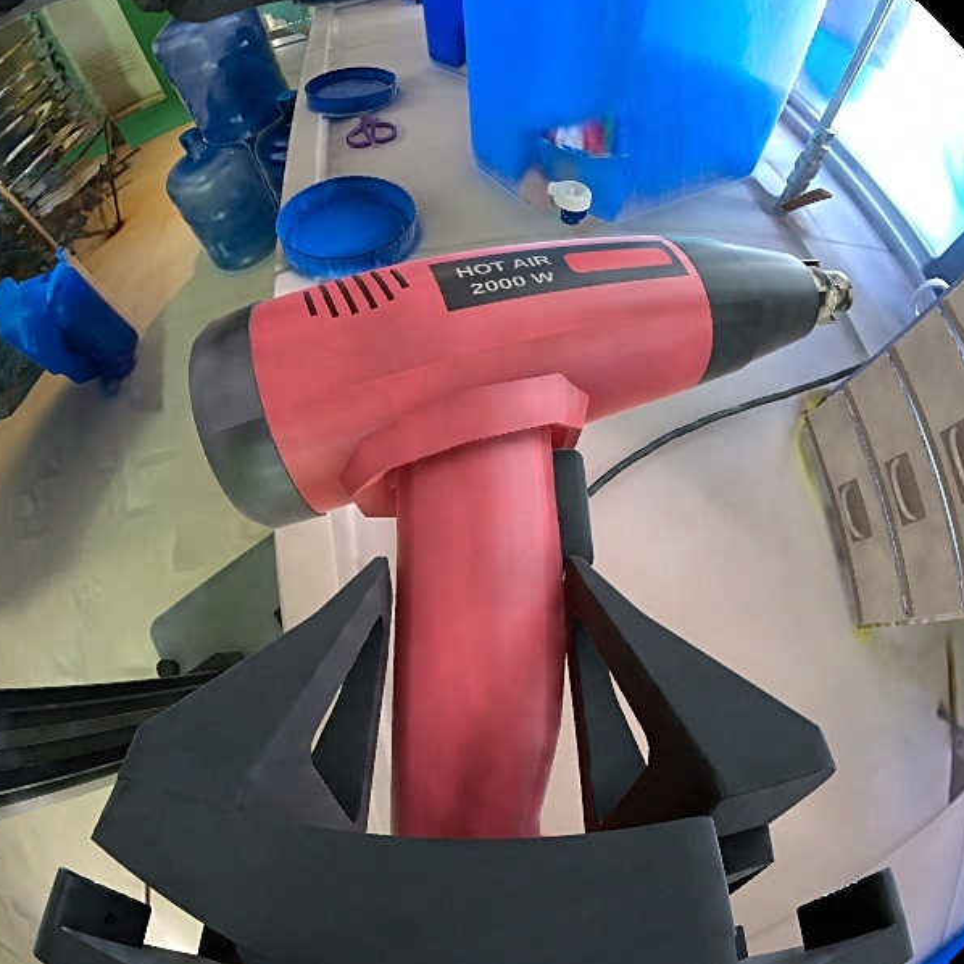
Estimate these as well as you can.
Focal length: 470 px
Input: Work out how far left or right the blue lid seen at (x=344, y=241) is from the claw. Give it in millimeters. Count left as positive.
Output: +109
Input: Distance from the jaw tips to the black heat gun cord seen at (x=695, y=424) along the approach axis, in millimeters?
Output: 187
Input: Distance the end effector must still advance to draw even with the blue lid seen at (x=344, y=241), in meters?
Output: 0.322
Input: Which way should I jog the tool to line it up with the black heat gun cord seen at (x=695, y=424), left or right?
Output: right
